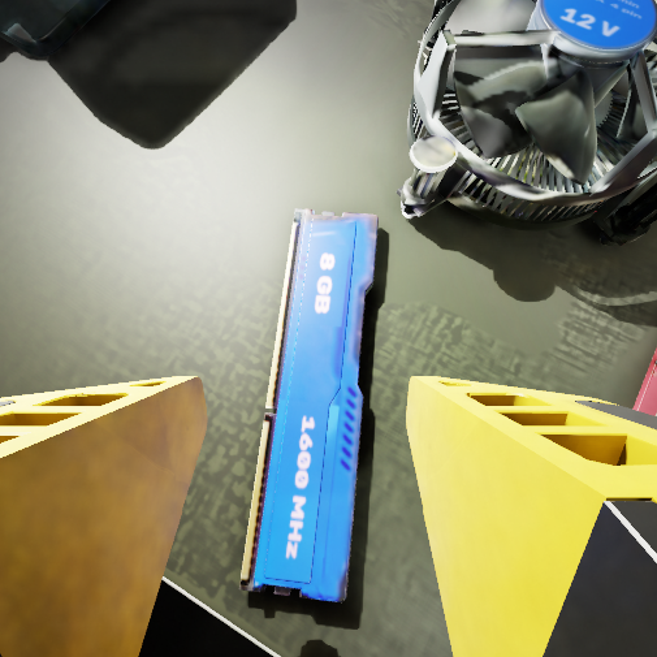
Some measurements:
For this image, determine the depth of point [517, 437]. I need it in inches.
1.7in.
am i right that the cpu cooler fan near [587, 137] is further from camera than point [318, 187]
No.
How far is the blue ram stick near [303, 452] from where the picture was taken, in inches?
5.0in.
How far do you reckon the blue ram stick near [303, 452] is from the cpu cooler fan near [587, 137], in inches?
5.2in.
